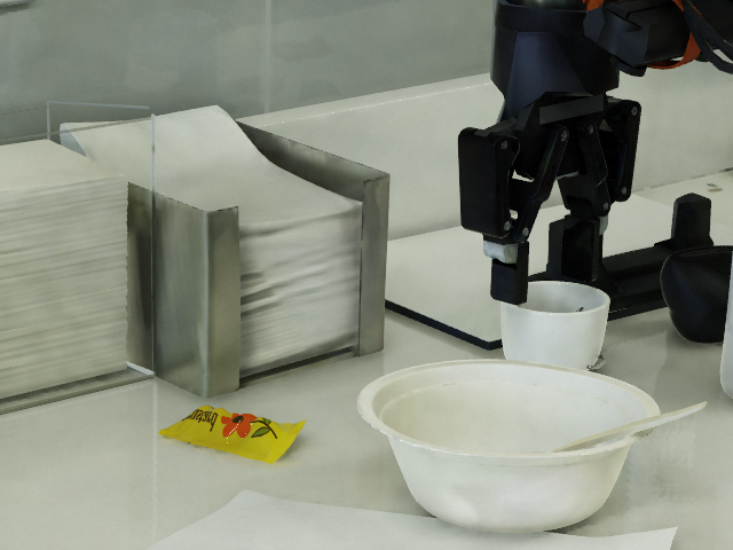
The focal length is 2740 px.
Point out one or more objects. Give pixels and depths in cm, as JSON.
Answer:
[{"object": "spoon", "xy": [685, 411], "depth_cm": 135.0}, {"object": "white bowl", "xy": [487, 477], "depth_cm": 135.3}, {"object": "yellow packet", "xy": [243, 427], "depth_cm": 149.8}, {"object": "napkin holder", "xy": [186, 241], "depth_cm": 155.4}]

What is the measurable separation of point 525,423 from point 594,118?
201 millimetres

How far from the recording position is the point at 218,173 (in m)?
1.66

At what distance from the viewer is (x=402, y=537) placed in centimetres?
137.7

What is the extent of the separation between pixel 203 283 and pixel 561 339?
20.9 centimetres

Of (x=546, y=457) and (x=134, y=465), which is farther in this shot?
(x=134, y=465)

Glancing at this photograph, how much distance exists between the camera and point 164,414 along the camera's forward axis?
5.065 ft

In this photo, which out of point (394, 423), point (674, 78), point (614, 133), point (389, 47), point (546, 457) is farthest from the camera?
point (674, 78)

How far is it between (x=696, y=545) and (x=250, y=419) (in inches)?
10.49

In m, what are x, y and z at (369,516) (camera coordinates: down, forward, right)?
(0.123, 1.403, 0.001)

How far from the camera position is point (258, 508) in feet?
4.63

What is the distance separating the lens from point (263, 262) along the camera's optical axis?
5.191 ft

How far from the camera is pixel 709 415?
1560 millimetres

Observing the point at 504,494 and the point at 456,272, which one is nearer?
the point at 504,494

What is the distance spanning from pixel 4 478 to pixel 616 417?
1.064ft

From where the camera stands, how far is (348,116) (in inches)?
71.13

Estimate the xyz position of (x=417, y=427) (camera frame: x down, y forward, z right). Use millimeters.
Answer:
(81, 1449, 27)

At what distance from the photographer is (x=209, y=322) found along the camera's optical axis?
155.4 centimetres
